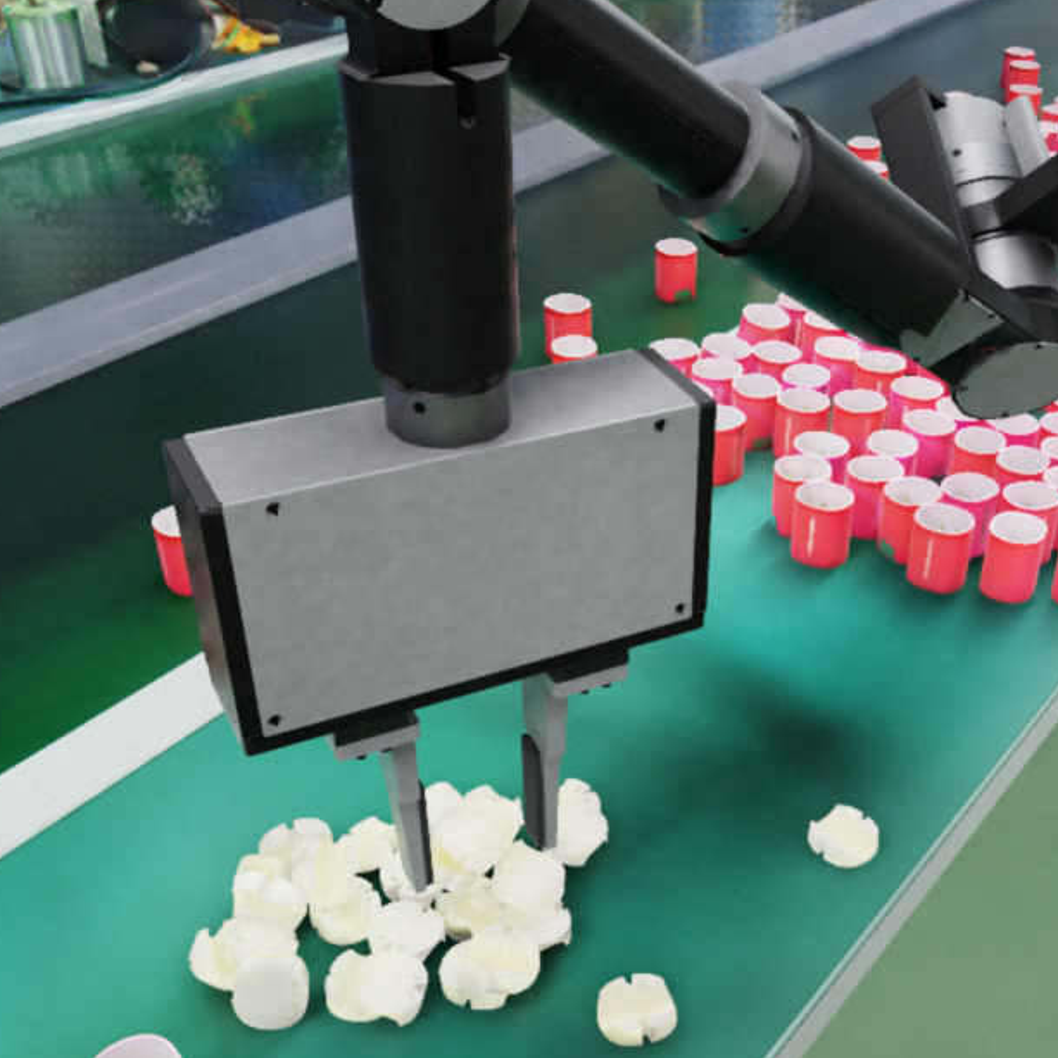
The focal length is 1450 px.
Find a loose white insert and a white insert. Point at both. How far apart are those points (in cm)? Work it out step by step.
Loose white insert: at (529, 870), depth: about 55.1 cm
White insert: at (332, 877), depth: about 55.1 cm
Difference in the image plane: about 7.4 cm
Depth difference = 55.1 - 55.1 = 0.0 cm
Straight-line distance = sqrt(difference in the image plane^2 + depth difference^2) = sqrt(7.4^2 + 0.0^2) = 7.4 cm
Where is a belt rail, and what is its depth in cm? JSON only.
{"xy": [178, 705], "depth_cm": 64.8}
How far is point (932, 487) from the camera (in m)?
0.760
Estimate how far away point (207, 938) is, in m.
0.518
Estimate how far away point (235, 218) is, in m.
1.150
